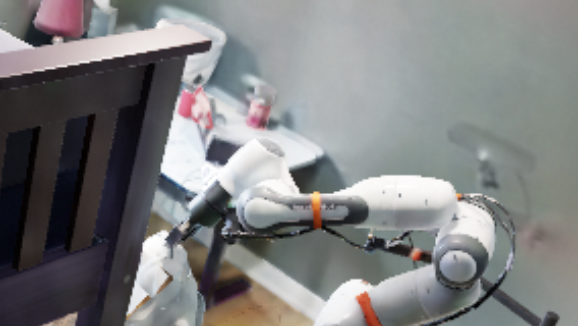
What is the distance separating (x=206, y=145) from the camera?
3.682m

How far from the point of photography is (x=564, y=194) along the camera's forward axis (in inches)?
135.14

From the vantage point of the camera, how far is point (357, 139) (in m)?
3.866

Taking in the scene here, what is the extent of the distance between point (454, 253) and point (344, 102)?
79.44 inches

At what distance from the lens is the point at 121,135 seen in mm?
1422

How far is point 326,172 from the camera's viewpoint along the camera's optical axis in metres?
3.979

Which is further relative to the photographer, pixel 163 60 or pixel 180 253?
pixel 180 253

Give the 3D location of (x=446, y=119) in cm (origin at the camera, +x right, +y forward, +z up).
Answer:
(56.1, 363.0, 15.3)

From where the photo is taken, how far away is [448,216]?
6.374 ft

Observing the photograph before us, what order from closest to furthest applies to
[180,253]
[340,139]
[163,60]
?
[163,60] < [180,253] < [340,139]

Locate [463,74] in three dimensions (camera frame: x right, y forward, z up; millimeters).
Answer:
(603, 3561, 307)

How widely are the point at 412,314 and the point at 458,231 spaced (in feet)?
0.718

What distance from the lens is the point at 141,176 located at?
1.449m

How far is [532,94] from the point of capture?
3.432 meters

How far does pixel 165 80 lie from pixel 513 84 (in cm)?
227.6

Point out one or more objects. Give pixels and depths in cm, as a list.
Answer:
- red-shaded lamp [64,5]: 379.0 cm

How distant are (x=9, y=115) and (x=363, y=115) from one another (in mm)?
2718
